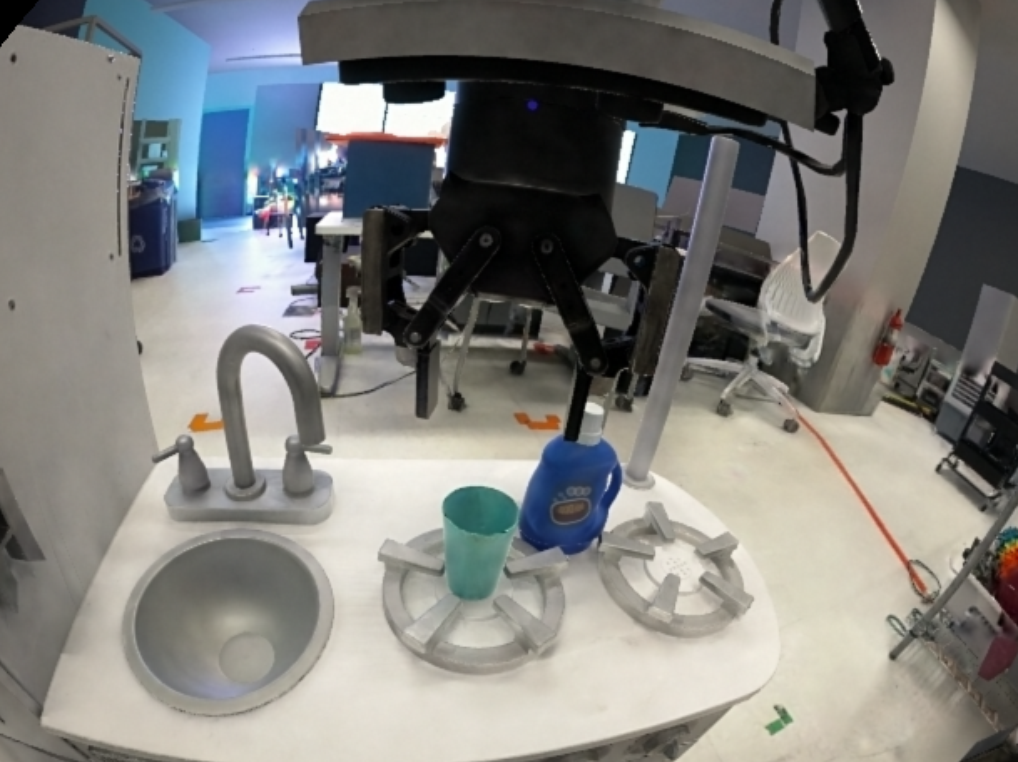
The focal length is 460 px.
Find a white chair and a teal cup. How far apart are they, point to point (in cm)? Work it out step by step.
White chair: pixel (776, 331), depth ≈ 167.3 cm
Teal cup: pixel (473, 515), depth ≈ 31.0 cm
Offset in the image plane ≈ 118.0 cm
Depth offset = 167.3 - 31.0 = 136.3 cm
Distance = √(offset in the image plane² + depth offset²) = √(118.0² + 136.3²) = 180.3 cm
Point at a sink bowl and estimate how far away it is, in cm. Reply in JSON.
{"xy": [221, 587], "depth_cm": 30.8}
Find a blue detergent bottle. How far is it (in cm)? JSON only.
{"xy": [564, 488], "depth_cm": 33.3}
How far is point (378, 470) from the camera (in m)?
0.426
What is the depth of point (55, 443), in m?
0.195
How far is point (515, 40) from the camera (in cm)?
7.8
